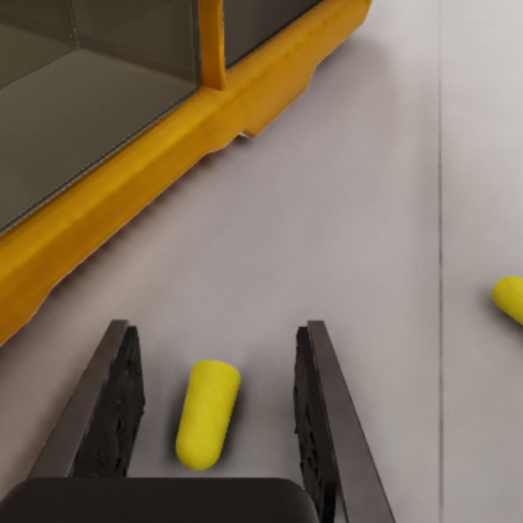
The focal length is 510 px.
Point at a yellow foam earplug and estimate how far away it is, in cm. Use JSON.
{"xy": [194, 449], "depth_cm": 11.3}
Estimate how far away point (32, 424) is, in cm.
12.7
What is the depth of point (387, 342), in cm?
14.4
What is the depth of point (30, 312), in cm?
13.6
